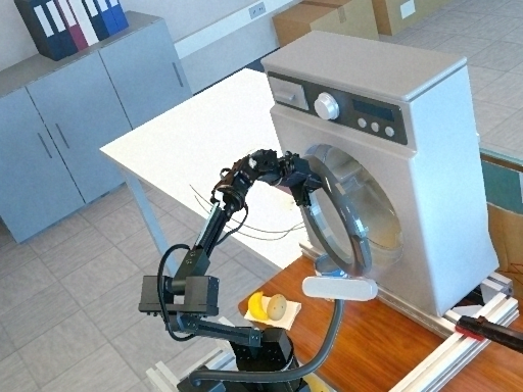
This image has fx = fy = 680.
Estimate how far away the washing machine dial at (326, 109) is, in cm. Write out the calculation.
Actual span ≈ 4.5 cm
Edges: (326, 93), (326, 119)
Span in the image = 119 − 93 = 26 px
Distance = focal length × actual span ÷ span in the image = 680 × 4.5 ÷ 26 = 117.7 cm
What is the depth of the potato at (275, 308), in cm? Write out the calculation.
Actual span ≈ 5.5 cm
Edges: (273, 320), (279, 295)
Span in the image = √((279 − 273)² + (320 − 295)²) = 26 px
Distance = focal length × actual span ÷ span in the image = 680 × 5.5 ÷ 26 = 143.8 cm
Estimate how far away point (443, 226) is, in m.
1.15
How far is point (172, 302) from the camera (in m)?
0.91
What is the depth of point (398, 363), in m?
1.22
